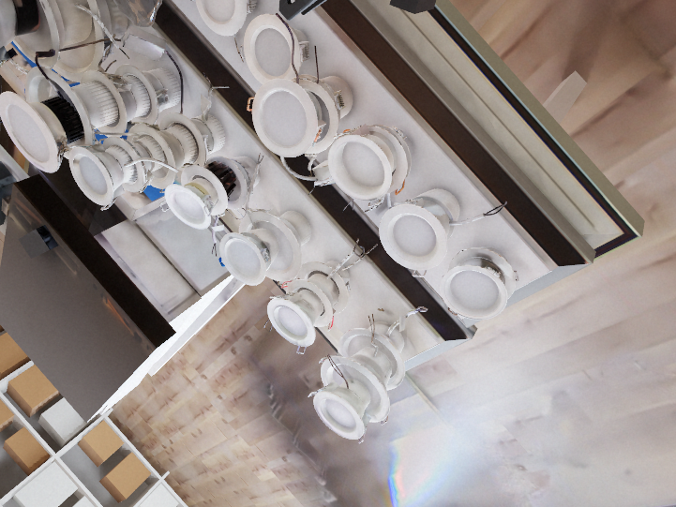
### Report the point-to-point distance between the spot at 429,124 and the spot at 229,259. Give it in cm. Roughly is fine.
38

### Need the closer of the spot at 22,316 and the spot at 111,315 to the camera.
spot at 111,315

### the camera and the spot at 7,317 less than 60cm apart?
No.

